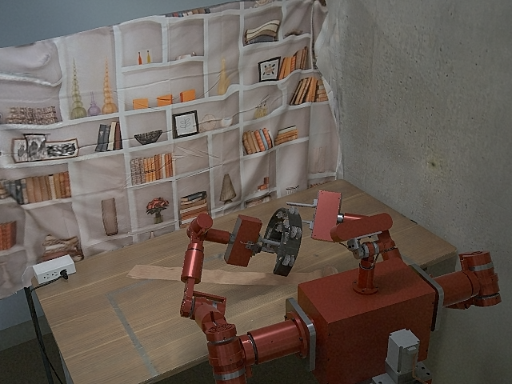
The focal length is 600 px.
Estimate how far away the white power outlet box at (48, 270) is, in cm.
210.0
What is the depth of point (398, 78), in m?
2.416
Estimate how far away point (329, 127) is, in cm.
280.2
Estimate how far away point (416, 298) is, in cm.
149.4
